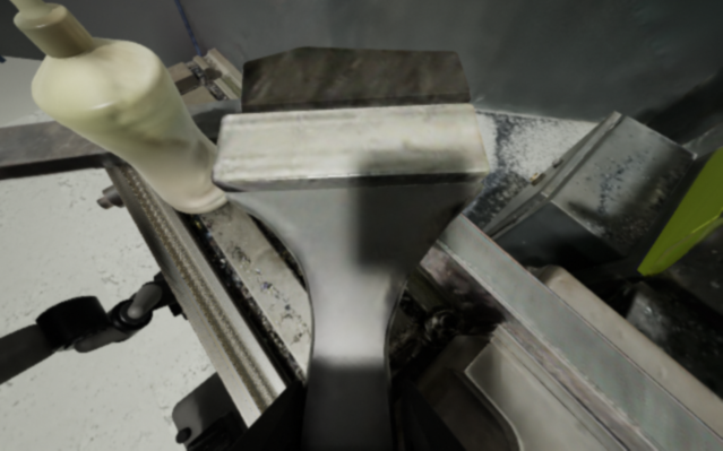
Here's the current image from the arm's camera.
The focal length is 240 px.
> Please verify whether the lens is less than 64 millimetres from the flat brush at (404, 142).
no
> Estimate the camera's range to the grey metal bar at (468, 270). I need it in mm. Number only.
141
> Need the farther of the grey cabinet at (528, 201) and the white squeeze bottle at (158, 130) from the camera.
grey cabinet
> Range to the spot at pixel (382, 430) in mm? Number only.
72
